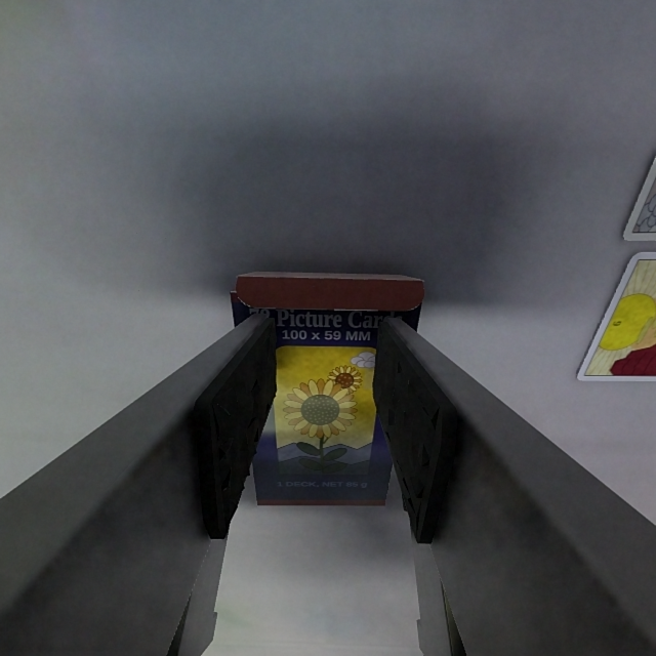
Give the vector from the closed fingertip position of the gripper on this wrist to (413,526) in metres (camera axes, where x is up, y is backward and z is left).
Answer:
(-0.022, 0.037, -0.014)

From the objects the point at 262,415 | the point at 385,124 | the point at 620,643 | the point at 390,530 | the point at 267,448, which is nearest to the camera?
the point at 620,643

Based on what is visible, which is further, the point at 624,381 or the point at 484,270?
the point at 624,381

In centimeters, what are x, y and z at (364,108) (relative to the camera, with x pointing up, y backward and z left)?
(7.1, -8.6, -1.2)

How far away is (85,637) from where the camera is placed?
1.9 centimetres

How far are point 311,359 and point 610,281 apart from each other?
0.405 ft

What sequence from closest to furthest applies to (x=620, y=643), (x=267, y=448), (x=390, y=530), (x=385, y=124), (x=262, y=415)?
(x=620, y=643) → (x=262, y=415) → (x=385, y=124) → (x=267, y=448) → (x=390, y=530)

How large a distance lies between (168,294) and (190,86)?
0.239 feet

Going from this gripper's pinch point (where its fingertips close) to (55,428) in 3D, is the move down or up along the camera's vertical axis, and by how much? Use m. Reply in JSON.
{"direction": "down", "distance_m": 0.047}

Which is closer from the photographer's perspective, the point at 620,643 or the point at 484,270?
the point at 620,643

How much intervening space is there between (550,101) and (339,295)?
91 mm

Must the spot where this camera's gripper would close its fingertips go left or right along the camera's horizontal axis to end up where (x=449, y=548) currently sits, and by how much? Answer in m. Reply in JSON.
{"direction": "right", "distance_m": 0.017}

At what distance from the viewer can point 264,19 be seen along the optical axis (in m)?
0.078

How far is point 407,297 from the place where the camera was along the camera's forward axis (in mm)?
78

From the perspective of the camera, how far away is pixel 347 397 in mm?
98

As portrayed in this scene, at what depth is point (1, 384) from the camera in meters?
0.137

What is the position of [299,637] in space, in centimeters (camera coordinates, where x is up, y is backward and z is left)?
(-29.5, -25.5, 2.7)

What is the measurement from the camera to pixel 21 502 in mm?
19

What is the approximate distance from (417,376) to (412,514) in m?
0.021

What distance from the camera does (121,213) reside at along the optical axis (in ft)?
0.331

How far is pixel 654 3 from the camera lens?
0.075 m

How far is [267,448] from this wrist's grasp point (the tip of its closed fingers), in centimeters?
5.5

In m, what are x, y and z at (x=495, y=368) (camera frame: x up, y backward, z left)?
(-0.019, -0.125, -0.079)

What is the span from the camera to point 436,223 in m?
0.100

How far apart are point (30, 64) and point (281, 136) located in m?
0.080

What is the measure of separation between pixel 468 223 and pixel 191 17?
0.108 metres

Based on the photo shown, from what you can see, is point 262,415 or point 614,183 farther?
point 614,183
